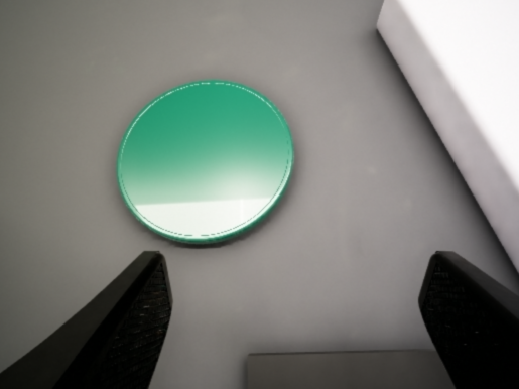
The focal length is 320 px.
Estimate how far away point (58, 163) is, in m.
0.167
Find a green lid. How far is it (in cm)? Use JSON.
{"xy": [204, 193], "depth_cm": 14.8}
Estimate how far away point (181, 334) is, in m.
0.136
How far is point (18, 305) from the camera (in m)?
0.143
